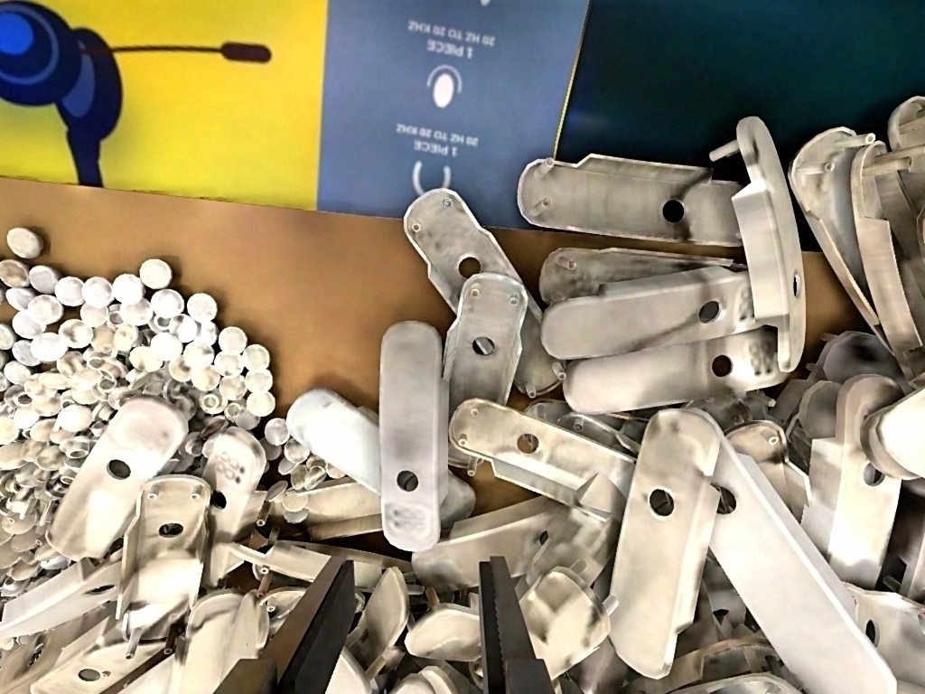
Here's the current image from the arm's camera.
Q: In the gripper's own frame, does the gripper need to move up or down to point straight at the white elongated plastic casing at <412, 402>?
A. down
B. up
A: B.
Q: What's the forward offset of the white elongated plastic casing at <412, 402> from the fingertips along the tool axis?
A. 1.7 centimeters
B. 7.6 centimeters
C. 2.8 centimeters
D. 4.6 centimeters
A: D.
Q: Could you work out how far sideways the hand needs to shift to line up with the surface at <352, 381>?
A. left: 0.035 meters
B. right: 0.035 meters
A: A.
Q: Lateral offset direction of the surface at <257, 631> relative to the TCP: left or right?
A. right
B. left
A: B.
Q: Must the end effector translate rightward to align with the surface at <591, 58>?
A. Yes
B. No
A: A.
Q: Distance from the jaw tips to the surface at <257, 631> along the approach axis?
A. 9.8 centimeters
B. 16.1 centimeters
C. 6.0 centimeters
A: C.
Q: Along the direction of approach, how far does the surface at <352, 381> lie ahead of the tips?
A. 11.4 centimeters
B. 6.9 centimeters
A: B.
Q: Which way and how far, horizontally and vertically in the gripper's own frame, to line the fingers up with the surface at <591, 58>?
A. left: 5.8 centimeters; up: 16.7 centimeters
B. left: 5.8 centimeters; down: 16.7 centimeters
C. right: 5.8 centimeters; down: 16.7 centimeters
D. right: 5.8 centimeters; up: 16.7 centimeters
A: D.
